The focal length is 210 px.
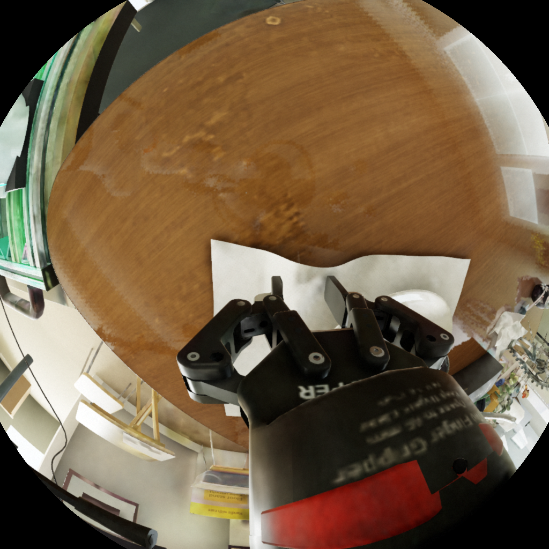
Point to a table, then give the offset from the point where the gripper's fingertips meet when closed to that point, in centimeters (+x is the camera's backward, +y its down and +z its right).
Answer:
(109, 432), offset (-42.1, 73.6, -79.9)

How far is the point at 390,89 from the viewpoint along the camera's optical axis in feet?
0.455

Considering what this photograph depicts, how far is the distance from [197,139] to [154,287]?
0.156m

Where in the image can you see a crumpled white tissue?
(507, 334)

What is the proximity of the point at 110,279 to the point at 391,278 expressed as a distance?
0.321m

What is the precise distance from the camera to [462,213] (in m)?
0.190

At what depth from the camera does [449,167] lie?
0.169 metres

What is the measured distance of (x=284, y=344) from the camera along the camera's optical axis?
9.1 cm

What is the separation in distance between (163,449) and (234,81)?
1.156 m

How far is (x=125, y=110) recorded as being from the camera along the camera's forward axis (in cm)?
13.4

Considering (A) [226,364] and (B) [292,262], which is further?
(B) [292,262]

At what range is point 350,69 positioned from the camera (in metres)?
0.132

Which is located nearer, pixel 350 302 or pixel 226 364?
pixel 226 364

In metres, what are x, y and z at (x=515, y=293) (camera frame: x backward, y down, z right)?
(-0.252, 0.042, 0.526)

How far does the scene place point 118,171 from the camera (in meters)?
0.159

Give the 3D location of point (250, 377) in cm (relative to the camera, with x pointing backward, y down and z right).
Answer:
(-7.3, 3.8, -0.9)

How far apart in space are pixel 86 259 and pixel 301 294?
0.828 feet

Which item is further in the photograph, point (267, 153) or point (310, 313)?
point (310, 313)

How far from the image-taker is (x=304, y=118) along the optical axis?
0.154 meters
